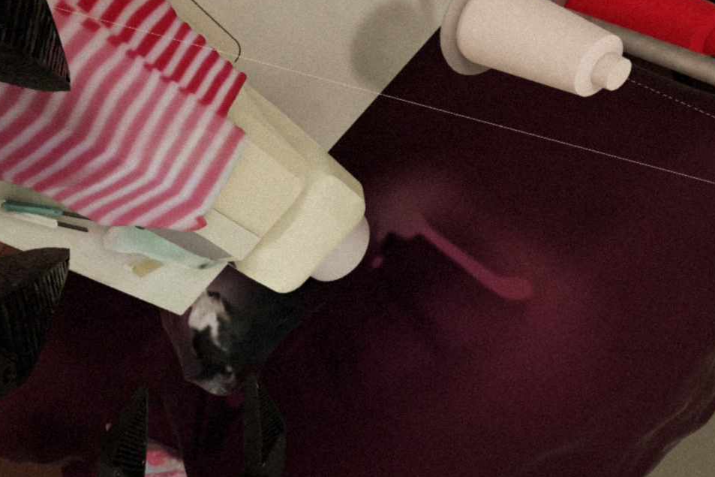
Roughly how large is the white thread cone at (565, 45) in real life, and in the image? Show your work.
Real size ≈ 12.9 cm
Edge pixels: (462, 11), (630, 67)
Size in the image = √((630 − 462)² + (67 − 11)²) = 177 px
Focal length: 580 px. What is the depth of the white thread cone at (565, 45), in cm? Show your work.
Depth = focal length × real size ÷ size in the image = 580 × 12.9 ÷ 177 = 42.3 cm
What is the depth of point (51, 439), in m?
1.24
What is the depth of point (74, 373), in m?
1.20
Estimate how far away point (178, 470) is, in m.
1.26
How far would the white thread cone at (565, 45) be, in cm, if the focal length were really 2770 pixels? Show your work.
Depth = focal length × real size ÷ size in the image = 2770 × 12.9 ÷ 177 = 201.9 cm
